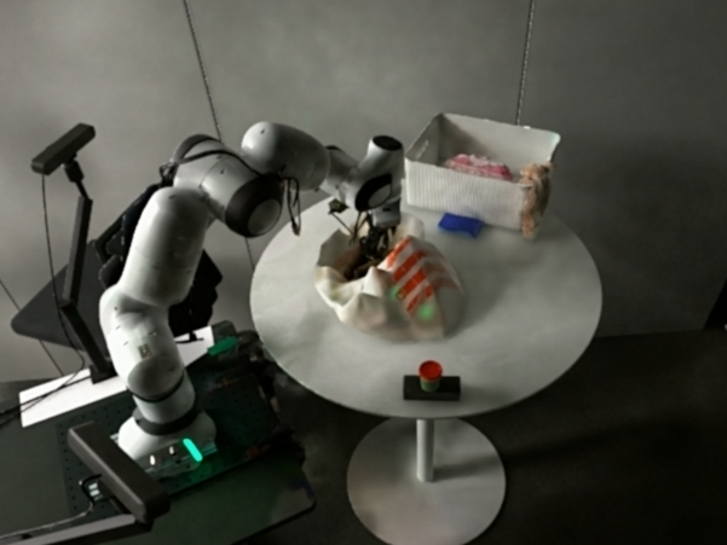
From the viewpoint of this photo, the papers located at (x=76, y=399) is 5 ft away.
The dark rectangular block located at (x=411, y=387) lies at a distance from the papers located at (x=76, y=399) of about 3 ft.
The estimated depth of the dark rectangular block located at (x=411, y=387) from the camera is 4 ft.
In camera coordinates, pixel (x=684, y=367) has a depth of 9 ft.
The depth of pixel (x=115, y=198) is 7 ft.
